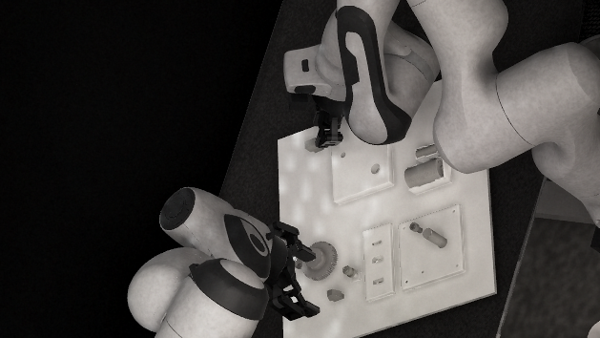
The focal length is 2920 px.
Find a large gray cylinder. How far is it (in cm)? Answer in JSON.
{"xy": [416, 174], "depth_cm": 442.4}
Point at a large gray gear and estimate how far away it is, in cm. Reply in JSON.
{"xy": [318, 266], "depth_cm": 450.1}
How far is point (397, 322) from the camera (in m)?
4.388
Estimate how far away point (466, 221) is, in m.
4.375
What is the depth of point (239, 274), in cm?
375.2
